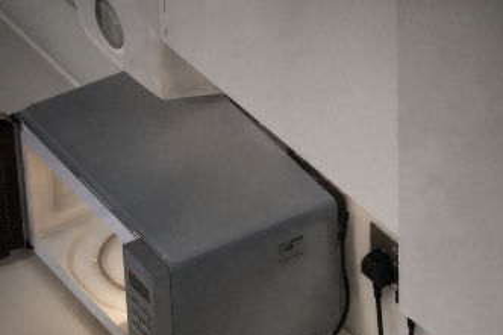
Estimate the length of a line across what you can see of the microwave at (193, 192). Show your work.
Real span ~ 35.7 cm
Opposite edges: (87, 307), (256, 125)
Span in the image = sqrt((256 - 87)**2 + (307 - 125)**2) = 248 px
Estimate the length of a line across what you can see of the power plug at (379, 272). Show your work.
Real span ~ 5.2 cm
Opposite edges: (370, 251), (386, 286)
Span in the image = sqrt((386 - 370)**2 + (286 - 251)**2) = 38 px
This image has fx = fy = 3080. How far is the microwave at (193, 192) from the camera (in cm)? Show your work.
Depth = focal length * real span / span in the image = 3080 * 35.7 / 248 = 443.4 cm
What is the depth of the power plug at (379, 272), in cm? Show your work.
Depth = focal length * real span / span in the image = 3080 * 5.2 / 38 = 421.5 cm
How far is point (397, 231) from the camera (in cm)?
354.7
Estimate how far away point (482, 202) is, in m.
3.223
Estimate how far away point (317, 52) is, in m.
3.547
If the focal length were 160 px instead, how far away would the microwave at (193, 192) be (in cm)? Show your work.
Depth = focal length * real span / span in the image = 160 * 35.7 / 248 = 23.0 cm
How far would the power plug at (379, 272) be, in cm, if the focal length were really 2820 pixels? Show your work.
Depth = focal length * real span / span in the image = 2820 * 5.2 / 38 = 385.9 cm
